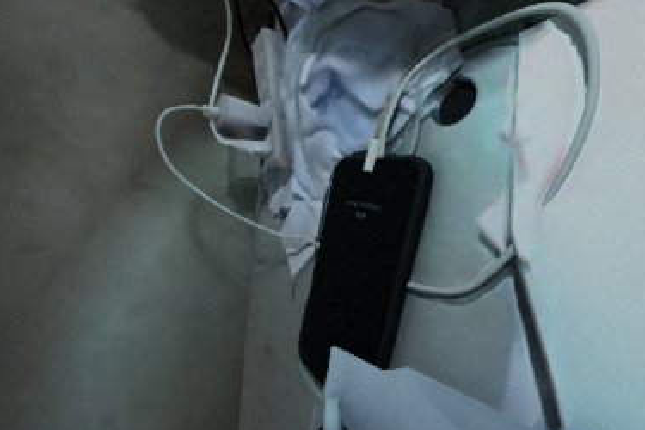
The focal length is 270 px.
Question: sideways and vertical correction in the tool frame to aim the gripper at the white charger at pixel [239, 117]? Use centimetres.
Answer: Left 8.0 cm, up 21.8 cm

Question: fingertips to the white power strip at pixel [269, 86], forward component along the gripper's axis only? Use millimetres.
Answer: Around 64 mm

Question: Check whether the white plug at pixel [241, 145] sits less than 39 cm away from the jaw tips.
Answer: Yes

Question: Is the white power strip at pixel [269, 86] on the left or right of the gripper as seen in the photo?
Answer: Left

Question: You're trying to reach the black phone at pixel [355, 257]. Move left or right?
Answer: Right

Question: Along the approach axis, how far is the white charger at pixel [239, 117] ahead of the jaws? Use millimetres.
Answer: Around 57 mm

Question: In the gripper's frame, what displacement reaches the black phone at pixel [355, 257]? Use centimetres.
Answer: Right 1.5 cm, up 9.4 cm, forward 1.2 cm

